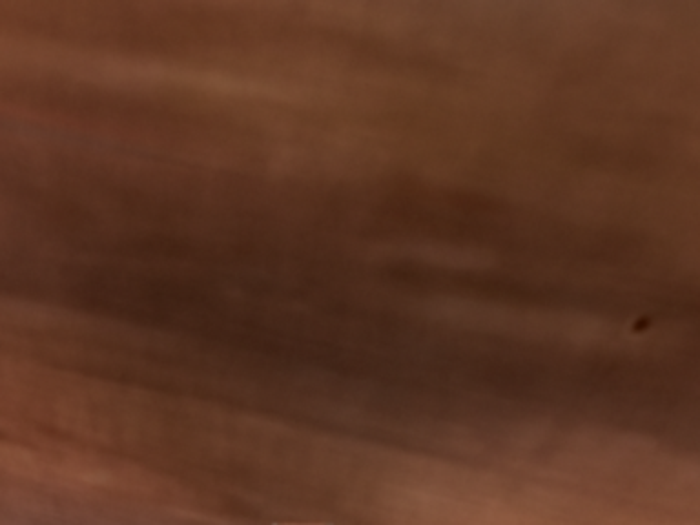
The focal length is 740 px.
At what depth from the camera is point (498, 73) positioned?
0.392ft

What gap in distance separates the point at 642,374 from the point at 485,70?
0.066m

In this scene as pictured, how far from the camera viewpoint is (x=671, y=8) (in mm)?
111

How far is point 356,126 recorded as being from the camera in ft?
0.418

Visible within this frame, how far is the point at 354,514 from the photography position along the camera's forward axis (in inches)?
6.88

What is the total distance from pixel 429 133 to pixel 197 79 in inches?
1.62

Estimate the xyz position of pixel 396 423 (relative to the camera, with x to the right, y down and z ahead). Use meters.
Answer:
(0.010, 0.035, 0.159)

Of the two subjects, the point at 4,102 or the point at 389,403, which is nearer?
the point at 4,102

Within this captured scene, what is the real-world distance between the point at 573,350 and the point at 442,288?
2.8 centimetres

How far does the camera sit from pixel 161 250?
5.76 inches

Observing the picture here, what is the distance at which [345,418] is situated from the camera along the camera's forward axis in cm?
16.0

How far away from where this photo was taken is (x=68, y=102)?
13.3cm

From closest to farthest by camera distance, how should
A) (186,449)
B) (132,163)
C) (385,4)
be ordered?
(385,4)
(132,163)
(186,449)

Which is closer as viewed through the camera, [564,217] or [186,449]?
[564,217]

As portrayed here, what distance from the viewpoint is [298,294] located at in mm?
146

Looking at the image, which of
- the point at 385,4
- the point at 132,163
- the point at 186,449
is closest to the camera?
the point at 385,4

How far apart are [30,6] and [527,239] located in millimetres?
96

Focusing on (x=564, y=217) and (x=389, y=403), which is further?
(x=389, y=403)

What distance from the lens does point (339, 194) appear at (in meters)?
0.134

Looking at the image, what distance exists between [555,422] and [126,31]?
0.363 ft

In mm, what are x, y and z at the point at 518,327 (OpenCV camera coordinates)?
(32, 12, 142)

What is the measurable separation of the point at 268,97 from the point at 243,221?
2.5 centimetres

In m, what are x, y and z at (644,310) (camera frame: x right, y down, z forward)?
(0.053, 0.009, 0.136)
